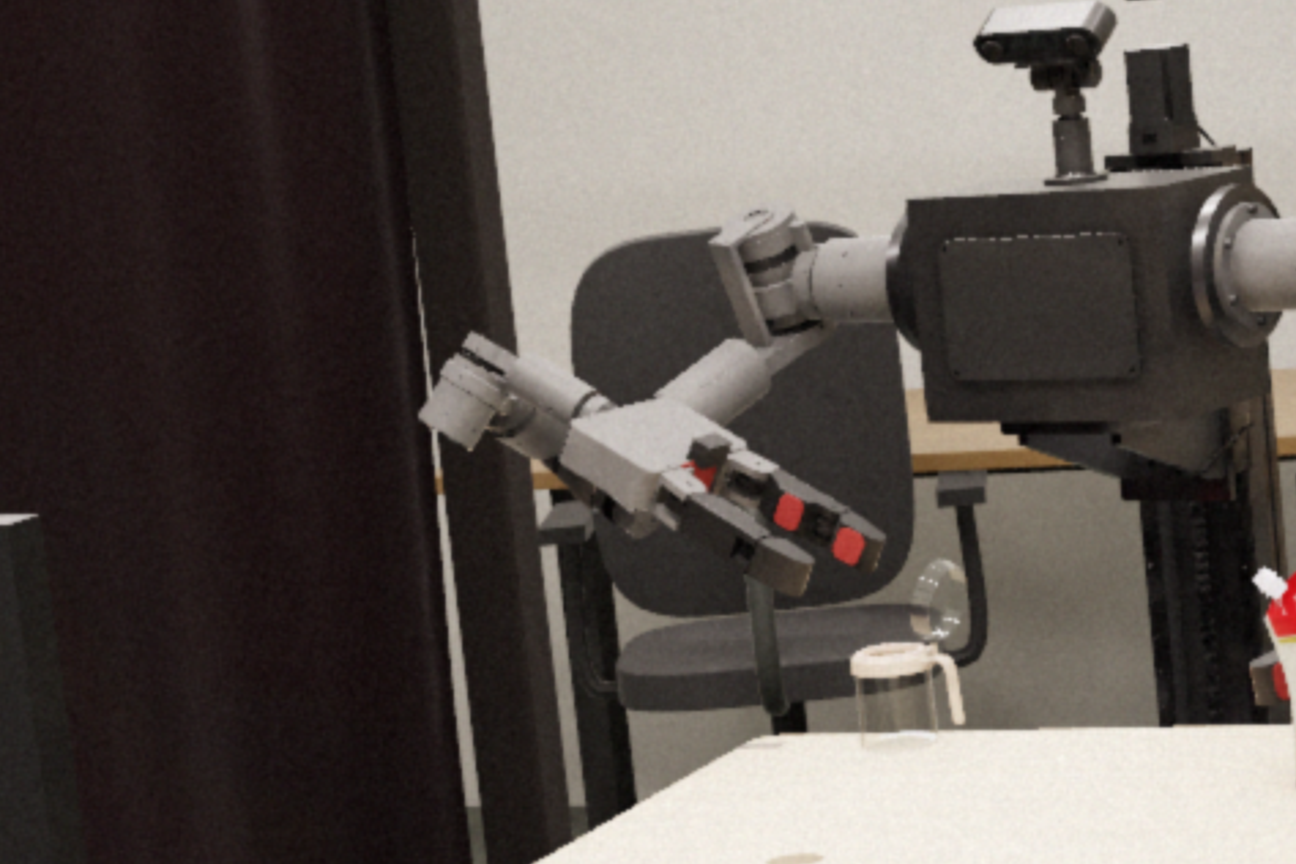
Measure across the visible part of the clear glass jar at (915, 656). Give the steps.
Actual size ≈ 9.3 cm
Edges: (855, 655), (950, 657)
Apparent size = √((950 − 855)² + (657 − 655)²) = 95 px
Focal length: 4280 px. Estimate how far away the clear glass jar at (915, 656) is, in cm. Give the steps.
Distance = focal length × actual size / apparent size = 4280 × 9.3 / 95 = 419.0 cm
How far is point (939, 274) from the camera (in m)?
4.513
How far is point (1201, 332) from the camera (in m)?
4.390
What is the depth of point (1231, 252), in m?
4.338
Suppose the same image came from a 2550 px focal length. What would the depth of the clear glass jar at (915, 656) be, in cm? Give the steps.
Distance = focal length × actual size / apparent size = 2550 × 9.3 / 95 = 249.6 cm
